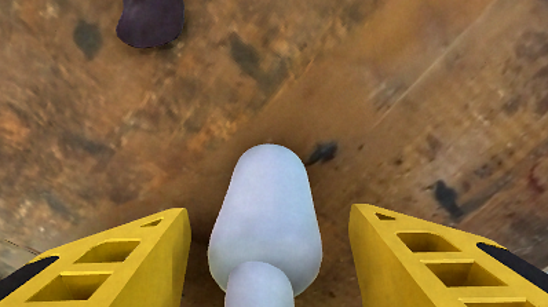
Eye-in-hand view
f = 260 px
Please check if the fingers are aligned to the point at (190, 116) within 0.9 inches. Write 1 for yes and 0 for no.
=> 0
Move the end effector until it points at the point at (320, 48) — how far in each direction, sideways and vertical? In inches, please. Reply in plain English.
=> 1 inch to the right and 2 inches up.
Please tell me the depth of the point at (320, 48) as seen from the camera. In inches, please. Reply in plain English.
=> Maybe 4 inches.
